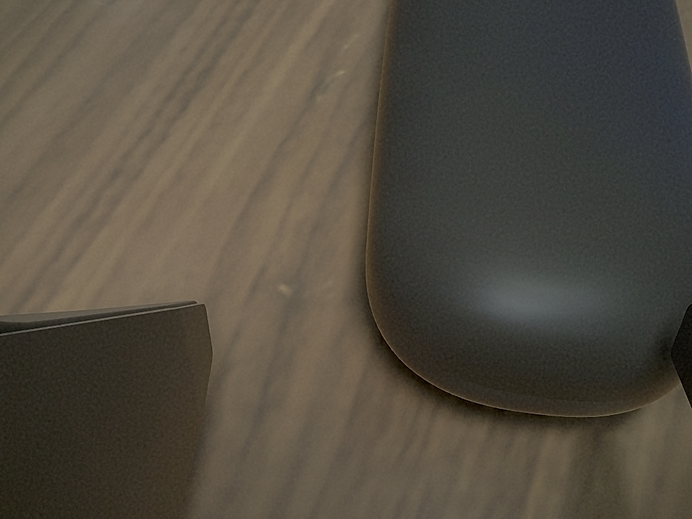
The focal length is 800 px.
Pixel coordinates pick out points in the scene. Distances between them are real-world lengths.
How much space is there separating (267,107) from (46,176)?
0.183 ft

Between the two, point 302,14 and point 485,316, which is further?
point 302,14

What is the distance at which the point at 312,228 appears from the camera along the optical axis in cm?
18.1

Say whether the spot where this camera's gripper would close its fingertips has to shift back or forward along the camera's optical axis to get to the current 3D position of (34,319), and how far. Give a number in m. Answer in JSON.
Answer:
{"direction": "back", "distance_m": 0.059}

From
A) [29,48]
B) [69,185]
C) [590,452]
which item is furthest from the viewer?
[29,48]

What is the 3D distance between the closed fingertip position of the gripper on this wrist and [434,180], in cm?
3.1

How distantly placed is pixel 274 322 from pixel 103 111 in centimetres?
7.5

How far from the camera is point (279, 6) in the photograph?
0.227 meters

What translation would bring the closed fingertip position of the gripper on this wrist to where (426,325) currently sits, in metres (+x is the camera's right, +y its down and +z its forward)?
(-0.002, 0.001, 0.011)

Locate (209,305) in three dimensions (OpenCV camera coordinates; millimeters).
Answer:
(-29, 10, 168)

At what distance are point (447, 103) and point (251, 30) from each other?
0.286 ft

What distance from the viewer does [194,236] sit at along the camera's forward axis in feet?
0.586

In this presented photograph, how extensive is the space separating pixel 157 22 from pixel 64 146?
5.0cm

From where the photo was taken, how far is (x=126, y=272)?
172 mm

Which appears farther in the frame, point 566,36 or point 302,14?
point 302,14

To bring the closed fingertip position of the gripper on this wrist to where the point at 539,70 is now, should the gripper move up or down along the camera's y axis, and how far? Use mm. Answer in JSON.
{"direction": "up", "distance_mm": 48}

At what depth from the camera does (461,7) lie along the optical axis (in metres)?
0.170

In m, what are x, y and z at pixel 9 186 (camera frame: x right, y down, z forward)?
(-0.077, -0.017, 0.184)

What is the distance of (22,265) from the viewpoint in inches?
6.77

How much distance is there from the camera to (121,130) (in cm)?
19.6

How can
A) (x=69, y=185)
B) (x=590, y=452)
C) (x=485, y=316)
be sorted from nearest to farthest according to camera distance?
(x=485, y=316), (x=590, y=452), (x=69, y=185)

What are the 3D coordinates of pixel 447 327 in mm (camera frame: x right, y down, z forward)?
(17, 11, 134)

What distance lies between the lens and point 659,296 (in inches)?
5.20

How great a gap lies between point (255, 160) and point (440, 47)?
0.054 metres

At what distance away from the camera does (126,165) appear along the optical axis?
190 mm

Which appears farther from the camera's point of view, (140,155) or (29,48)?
(29,48)
